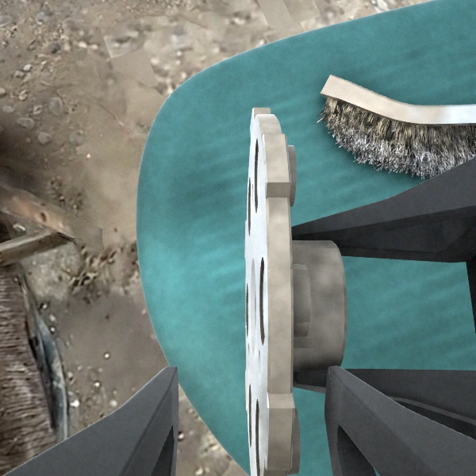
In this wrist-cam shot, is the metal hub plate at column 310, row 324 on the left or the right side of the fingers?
right
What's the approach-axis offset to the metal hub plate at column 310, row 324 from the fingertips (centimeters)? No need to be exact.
3
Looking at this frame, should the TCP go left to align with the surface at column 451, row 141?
no
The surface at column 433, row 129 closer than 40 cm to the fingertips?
yes
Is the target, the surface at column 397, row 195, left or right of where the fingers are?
right
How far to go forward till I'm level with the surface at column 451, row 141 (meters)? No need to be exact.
0.26
